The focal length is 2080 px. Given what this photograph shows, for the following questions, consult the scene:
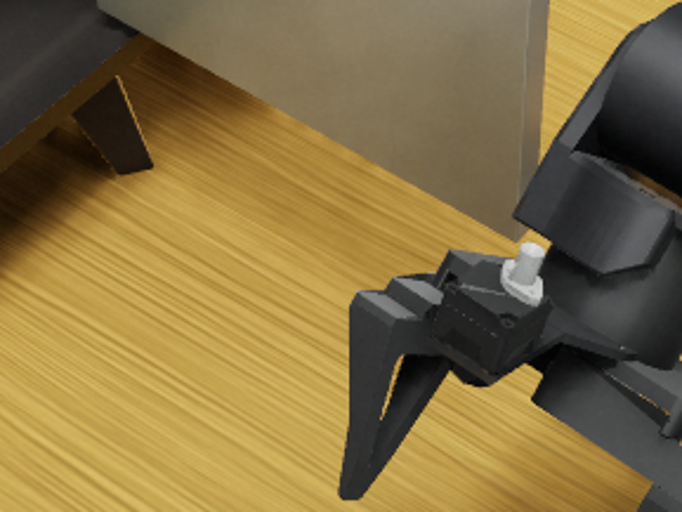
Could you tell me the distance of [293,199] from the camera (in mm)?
1128

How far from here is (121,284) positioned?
1.095 m

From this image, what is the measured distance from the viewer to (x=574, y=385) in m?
0.674

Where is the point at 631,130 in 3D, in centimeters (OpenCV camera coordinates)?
(9.5, -4.1, 68.1)

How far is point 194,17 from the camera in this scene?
0.979 meters

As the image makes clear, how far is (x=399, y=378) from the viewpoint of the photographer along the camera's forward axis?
2.481 ft

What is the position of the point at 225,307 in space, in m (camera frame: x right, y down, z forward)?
(-0.060, 0.027, 1.082)

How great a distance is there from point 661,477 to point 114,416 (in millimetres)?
439

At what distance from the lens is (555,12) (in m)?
1.212

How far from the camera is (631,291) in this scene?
67.5 cm

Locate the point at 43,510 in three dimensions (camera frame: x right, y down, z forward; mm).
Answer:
(-144, 123, 1006)

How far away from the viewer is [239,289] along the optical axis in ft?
3.575

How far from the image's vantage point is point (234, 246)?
3.636 feet
